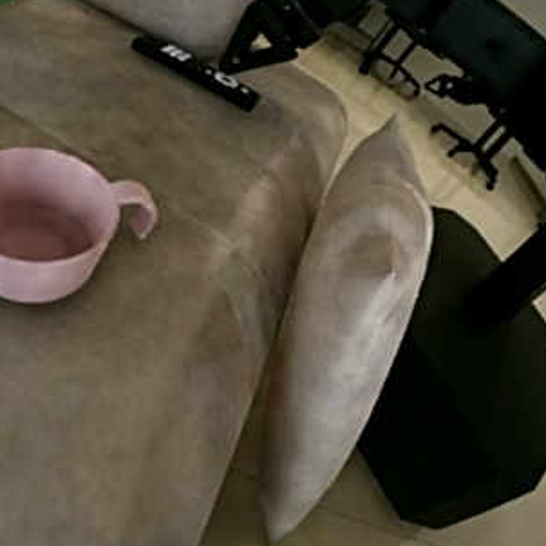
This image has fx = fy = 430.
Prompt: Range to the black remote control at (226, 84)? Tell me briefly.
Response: Approximately 17.4 inches.

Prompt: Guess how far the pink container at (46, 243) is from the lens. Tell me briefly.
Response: It's about 8.4 inches away.

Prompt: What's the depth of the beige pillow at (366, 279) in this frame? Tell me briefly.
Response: Roughly 8.2 inches from the viewpoint.

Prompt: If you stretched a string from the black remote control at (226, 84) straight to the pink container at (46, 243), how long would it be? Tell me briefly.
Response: About 12.0 inches apart.

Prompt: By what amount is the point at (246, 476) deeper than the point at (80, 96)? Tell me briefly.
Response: 10.1 inches more distance.

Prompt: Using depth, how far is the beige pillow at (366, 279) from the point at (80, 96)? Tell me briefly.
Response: Roughly 11.3 inches.

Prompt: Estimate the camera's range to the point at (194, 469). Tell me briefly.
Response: I'd estimate 7.9 inches.

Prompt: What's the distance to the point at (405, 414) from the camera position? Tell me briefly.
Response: 23.5 inches from the camera.

